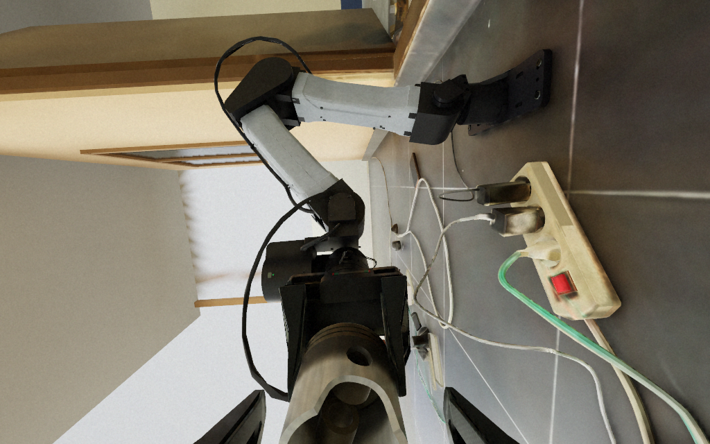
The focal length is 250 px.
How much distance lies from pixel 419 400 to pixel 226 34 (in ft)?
6.157

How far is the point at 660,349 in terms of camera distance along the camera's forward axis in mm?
214

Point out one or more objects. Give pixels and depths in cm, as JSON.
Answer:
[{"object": "black charger", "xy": [498, 193], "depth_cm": 32.0}, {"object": "green cord", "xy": [595, 347], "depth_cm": 22.2}, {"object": "thin white cable", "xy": [596, 380], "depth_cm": 25.3}, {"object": "cream power strip", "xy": [593, 292], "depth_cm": 24.6}, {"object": "boxy charger", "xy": [514, 220], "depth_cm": 30.1}]

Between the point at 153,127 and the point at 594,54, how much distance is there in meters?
1.643

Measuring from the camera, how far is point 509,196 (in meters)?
0.321

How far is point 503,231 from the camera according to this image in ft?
1.017

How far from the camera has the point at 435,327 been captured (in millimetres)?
840

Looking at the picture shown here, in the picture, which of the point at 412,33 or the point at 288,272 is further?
the point at 412,33

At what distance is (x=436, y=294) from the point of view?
811 millimetres

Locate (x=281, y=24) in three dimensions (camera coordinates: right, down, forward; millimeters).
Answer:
(-355, -958, 1195)

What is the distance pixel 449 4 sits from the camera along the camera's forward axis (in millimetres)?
463

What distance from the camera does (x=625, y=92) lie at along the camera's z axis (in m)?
0.229

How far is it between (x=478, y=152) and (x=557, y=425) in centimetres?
44.7

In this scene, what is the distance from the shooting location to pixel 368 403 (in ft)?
0.491

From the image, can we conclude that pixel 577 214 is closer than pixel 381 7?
Yes

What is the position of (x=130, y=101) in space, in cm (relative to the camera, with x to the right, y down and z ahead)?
(-82.4, -44.2, 90.4)

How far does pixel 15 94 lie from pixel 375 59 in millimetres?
1219

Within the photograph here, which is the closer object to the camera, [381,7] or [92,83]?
[92,83]
